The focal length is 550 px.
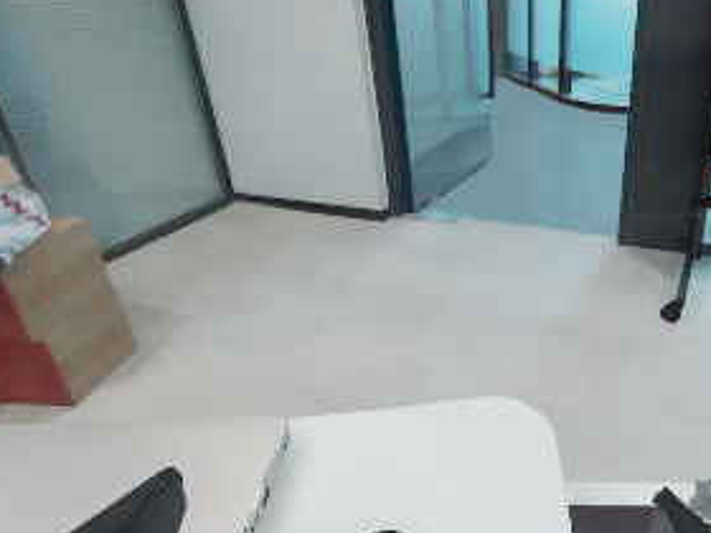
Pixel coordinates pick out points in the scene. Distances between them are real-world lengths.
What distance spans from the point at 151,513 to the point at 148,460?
34.5cm

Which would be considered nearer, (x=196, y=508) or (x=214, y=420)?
(x=196, y=508)

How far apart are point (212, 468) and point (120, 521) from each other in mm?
321

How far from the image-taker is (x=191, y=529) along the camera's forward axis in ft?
1.169

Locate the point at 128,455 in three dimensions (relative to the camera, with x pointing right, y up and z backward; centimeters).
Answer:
(-15.3, -13.4, -42.6)

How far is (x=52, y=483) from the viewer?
1.361 ft

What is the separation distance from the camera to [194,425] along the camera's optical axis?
442mm

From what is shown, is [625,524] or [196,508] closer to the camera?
[196,508]

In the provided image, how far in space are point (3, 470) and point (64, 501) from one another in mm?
67

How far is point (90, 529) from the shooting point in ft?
0.314

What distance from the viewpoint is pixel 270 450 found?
15.86 inches

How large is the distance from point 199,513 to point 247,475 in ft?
0.116

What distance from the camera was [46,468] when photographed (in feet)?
1.409

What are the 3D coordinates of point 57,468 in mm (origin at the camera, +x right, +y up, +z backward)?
(-199, -141, -428)

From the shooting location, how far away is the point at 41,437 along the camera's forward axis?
0.461 m

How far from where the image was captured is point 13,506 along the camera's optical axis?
40.3cm

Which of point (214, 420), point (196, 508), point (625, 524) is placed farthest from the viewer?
point (625, 524)

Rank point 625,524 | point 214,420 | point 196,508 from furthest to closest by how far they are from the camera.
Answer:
point 625,524
point 214,420
point 196,508

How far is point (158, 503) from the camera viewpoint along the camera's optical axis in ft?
0.343

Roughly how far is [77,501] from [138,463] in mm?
39

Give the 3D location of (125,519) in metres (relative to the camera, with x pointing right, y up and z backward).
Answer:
(-0.036, -0.041, -0.098)

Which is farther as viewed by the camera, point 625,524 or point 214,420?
point 625,524
